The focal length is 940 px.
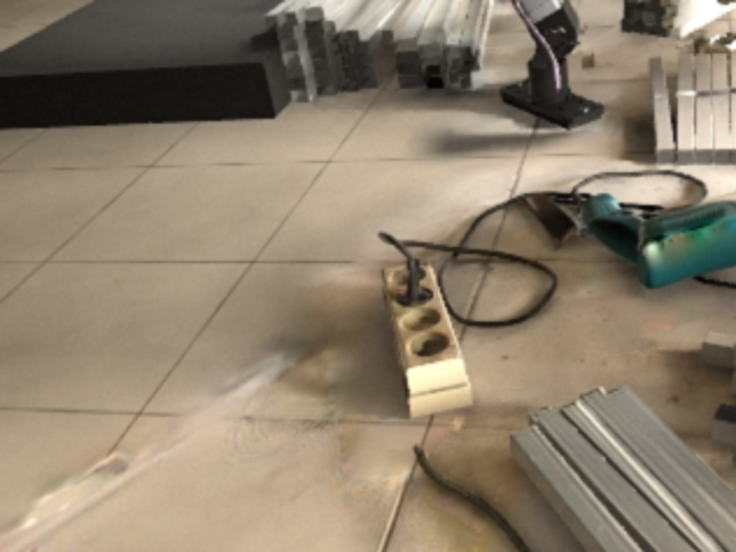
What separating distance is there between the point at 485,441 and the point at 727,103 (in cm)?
77.7

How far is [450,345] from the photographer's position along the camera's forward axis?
88.5 centimetres

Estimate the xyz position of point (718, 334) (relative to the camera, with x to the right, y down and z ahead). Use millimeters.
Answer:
(337, 55, 876)

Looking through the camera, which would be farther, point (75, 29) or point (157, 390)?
point (75, 29)

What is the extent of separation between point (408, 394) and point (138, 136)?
987 mm

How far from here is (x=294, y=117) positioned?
5.432 feet

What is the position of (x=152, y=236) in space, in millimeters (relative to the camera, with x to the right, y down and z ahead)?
(-292, -53, 1332)

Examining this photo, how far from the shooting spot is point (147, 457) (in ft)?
2.977

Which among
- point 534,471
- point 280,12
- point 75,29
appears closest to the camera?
point 534,471

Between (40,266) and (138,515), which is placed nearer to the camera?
(138,515)

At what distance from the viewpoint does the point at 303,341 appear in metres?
1.036

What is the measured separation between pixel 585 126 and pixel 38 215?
32.64 inches

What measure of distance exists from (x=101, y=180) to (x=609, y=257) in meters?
0.846

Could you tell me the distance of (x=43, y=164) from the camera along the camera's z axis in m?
1.648

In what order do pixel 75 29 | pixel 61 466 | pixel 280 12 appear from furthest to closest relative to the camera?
1. pixel 75 29
2. pixel 280 12
3. pixel 61 466

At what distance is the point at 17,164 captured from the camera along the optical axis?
1.668 meters

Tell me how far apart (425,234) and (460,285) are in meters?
0.143

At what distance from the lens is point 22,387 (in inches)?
41.46

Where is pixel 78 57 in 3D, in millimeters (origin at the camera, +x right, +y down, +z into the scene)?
(-528, -401, 1821)

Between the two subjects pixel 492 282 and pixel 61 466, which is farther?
pixel 492 282

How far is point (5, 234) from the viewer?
1420 millimetres

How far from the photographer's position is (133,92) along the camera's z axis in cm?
171.3

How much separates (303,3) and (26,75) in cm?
51.5
